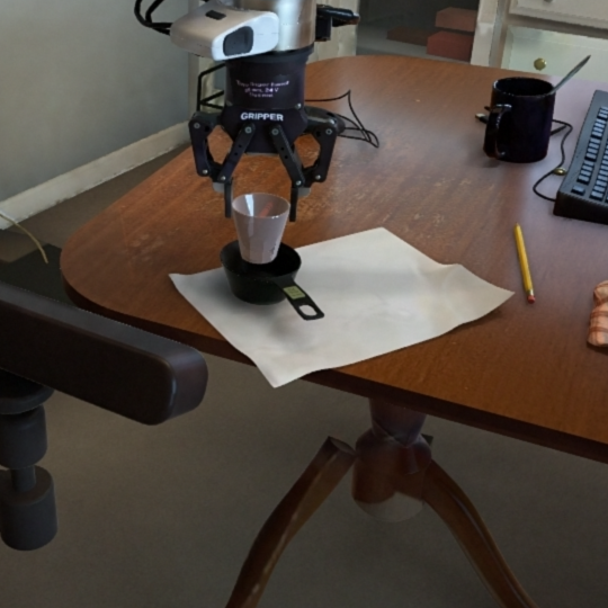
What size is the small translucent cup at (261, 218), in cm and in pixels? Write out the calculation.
Physical size ≈ 7.3 cm
Edges: (261, 192), (261, 263)
Apparent size = 263 − 192 = 71 px
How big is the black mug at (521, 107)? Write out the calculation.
Physical size ≈ 12.4 cm
Edges: (513, 163), (526, 77)
Apparent size = √((526 − 513)² + (163 − 77)²) = 87 px
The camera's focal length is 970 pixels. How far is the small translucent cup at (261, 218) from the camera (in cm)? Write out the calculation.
Depth = focal length × physical size ÷ apparent size = 970 × 7.3 ÷ 71 = 99.7 cm
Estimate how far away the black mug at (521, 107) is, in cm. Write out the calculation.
Depth = focal length × physical size ÷ apparent size = 970 × 12.4 ÷ 87 = 138.3 cm
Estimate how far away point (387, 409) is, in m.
1.430
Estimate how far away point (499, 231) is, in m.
1.131
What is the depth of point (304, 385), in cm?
223.5
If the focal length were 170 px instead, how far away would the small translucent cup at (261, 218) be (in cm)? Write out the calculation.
Depth = focal length × physical size ÷ apparent size = 170 × 7.3 ÷ 71 = 17.5 cm
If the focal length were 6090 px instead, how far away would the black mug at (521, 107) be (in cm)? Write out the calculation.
Depth = focal length × physical size ÷ apparent size = 6090 × 12.4 ÷ 87 = 868.0 cm
